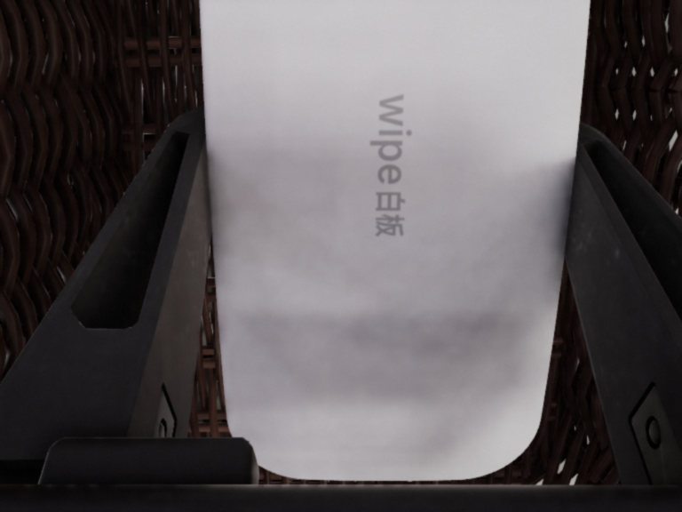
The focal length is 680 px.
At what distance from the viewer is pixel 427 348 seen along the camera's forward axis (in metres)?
0.12

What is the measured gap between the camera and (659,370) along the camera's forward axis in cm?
8.2

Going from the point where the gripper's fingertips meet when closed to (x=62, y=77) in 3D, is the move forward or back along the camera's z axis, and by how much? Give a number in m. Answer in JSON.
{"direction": "forward", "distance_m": 0.029}

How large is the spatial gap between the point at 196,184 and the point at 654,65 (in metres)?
0.11

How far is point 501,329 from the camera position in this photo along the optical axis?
0.12m

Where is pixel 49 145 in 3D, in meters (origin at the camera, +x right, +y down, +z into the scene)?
(-0.065, -0.024, 0.150)

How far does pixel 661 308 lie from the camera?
8.3 cm

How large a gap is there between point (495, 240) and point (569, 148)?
0.02m

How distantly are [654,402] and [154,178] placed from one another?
77mm

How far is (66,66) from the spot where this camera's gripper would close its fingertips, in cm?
8.0

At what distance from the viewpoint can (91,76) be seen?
0.16 m

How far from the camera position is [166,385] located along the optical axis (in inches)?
3.28

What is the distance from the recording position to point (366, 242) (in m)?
0.11

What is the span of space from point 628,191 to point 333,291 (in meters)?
0.05

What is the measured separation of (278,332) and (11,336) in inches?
2.32

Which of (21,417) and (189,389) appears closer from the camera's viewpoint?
(21,417)

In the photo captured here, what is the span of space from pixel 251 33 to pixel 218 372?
0.367ft

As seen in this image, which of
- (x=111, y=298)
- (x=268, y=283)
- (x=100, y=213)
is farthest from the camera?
(x=100, y=213)

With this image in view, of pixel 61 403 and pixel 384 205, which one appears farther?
pixel 384 205

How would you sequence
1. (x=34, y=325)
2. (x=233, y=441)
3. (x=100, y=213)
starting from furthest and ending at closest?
(x=100, y=213)
(x=34, y=325)
(x=233, y=441)

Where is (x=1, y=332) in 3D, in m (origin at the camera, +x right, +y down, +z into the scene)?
(-0.067, 0.015, 0.134)

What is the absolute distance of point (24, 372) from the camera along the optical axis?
0.07 m

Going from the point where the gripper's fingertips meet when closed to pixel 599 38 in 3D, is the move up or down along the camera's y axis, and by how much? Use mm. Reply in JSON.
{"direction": "up", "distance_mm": 31}

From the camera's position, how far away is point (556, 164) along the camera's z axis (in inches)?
4.32

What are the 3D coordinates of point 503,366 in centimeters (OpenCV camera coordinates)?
(3.0, 2.0, 12.3)

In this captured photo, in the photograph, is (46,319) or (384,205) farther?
(384,205)

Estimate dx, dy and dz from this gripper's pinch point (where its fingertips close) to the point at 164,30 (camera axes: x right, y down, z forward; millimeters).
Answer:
(-52, -32, 42)
